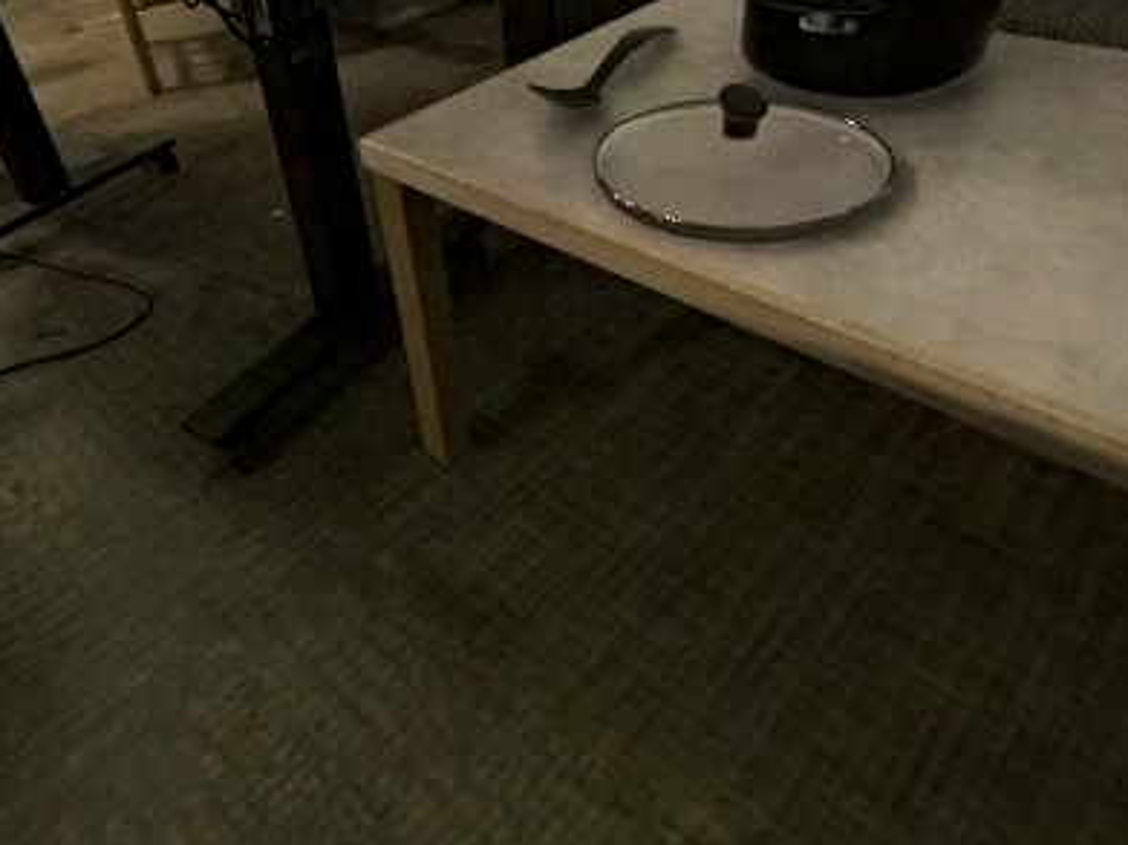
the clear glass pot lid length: 23.2cm
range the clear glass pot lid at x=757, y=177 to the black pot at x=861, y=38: 21.6cm
